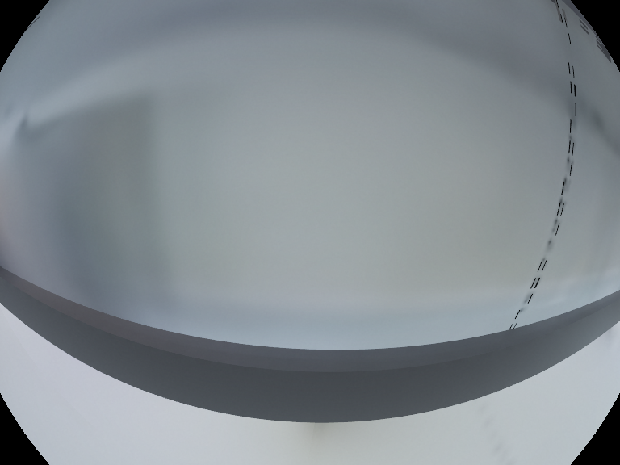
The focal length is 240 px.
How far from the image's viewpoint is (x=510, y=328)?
23.5 centimetres

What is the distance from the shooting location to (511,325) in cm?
23.3
